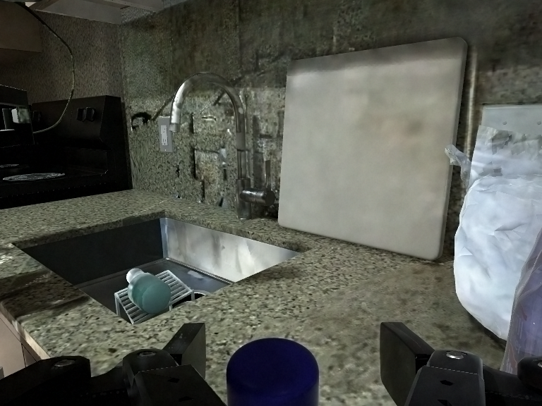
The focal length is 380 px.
Query: Estimate the distance from the camera to the cutting board at column 351, row 118. Roughly is fine.
Result: approximately 30 inches
Query: What's the depth of the dish brush at column 148, row 295 in this frame? Roughly is fine.
Result: approximately 22 inches
Query: Estimate the camera's range to the sink rack at column 170, row 304. Roughly is fine.
Result: approximately 24 inches
Query: Check whether pixel column 377, row 378 lies at a greater depth than the faucet at column 250, row 194. (Y/N)
Result: N
Query: Depth of pixel column 303, row 337 from the viewer? Roughly is fine.
Result: approximately 18 inches
Query: Pixel column 176, row 207 further away than pixel column 72, row 139? (Y/N)
Result: N
